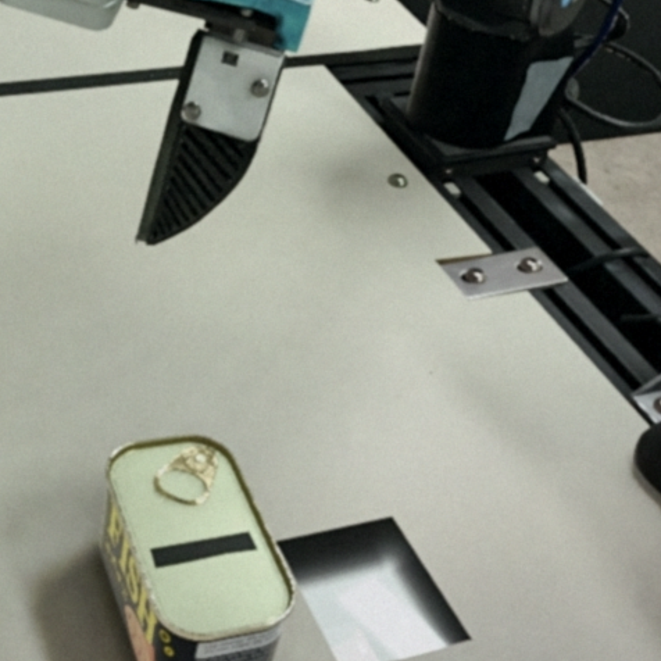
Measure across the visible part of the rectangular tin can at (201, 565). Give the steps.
True span ~ 7.0 cm
Endpoints: (115, 595), (274, 541)
Span in the image = sqrt((274 - 115)**2 + (595 - 541)**2) = 168 px
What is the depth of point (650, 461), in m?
0.668
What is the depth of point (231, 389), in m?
0.685
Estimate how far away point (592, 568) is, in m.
0.620
